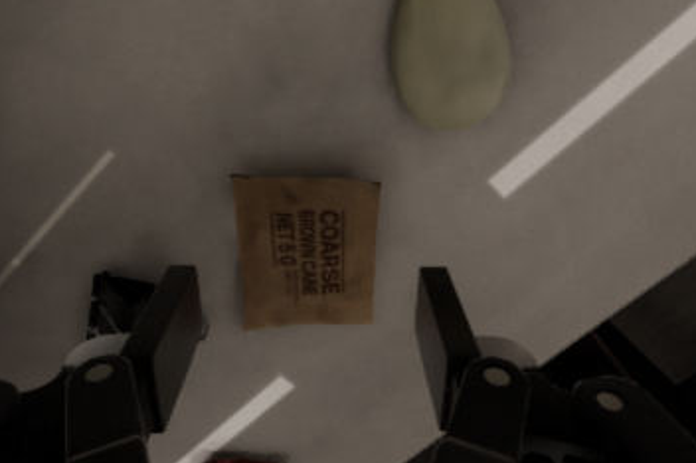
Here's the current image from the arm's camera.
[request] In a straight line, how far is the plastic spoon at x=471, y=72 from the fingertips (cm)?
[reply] Approximately 7.7 cm
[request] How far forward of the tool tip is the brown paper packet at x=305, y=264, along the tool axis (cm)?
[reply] Approximately 2.8 cm
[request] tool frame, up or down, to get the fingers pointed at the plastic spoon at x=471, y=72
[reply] Up
